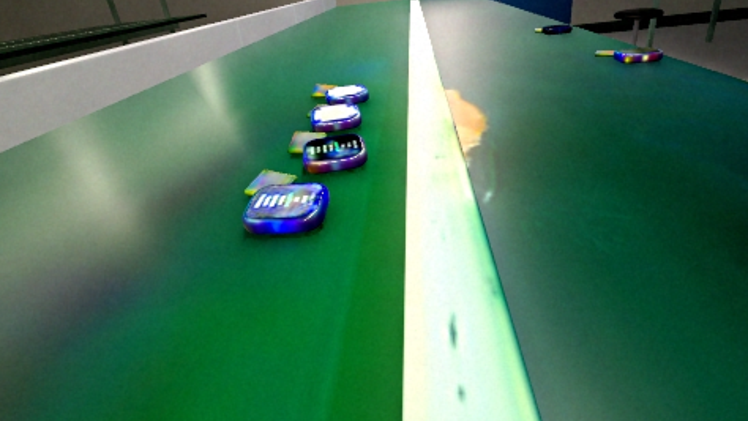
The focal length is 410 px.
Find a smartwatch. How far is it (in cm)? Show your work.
Location: (347, 119)
Edges: (311, 119), (361, 116)
Span in the image = sqrt((361 - 311)^2 + (119 - 116)^2) = 50 px
Real span: about 5.0 cm
Distance = focal length * real span / span in the image = 410 * 5.0 / 50 = 41.0 cm
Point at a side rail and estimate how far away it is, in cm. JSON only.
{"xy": [472, 380], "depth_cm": 14.2}
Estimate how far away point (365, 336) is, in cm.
17.0
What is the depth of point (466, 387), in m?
0.140
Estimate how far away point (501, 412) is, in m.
0.131
